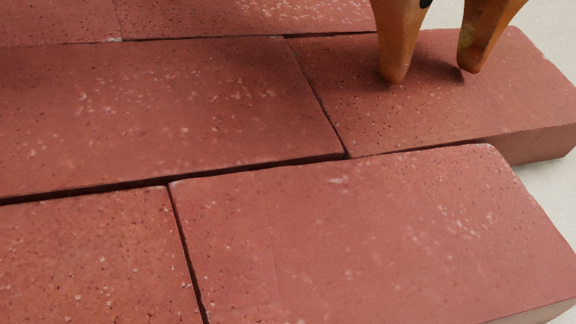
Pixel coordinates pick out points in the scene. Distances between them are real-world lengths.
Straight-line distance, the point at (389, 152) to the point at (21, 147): 0.228 m.
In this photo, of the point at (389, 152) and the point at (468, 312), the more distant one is the point at (389, 152).
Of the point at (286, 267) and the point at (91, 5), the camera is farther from the point at (91, 5).
